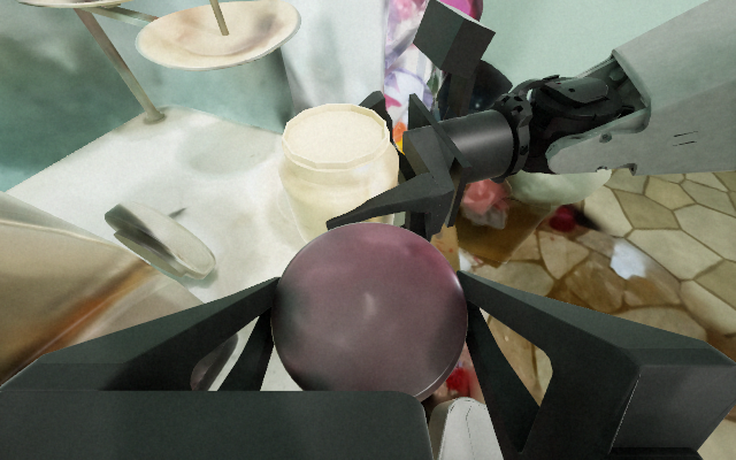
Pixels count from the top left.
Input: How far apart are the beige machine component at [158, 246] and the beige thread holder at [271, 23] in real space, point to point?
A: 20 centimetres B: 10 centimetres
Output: A: 20 centimetres
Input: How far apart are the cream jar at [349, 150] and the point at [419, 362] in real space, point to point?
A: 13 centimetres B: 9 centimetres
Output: A: 13 centimetres
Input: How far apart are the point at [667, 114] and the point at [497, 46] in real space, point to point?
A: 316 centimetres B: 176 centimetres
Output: B: 176 centimetres
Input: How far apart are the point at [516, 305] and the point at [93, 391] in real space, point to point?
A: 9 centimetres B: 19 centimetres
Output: A: 9 centimetres
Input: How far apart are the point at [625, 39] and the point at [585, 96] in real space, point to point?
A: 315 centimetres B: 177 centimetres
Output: B: 177 centimetres
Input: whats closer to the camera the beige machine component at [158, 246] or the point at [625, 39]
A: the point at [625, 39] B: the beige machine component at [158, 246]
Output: B: the beige machine component at [158, 246]
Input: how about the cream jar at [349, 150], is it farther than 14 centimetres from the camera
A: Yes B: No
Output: A: Yes
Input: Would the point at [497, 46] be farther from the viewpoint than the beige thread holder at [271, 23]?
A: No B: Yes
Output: B: Yes
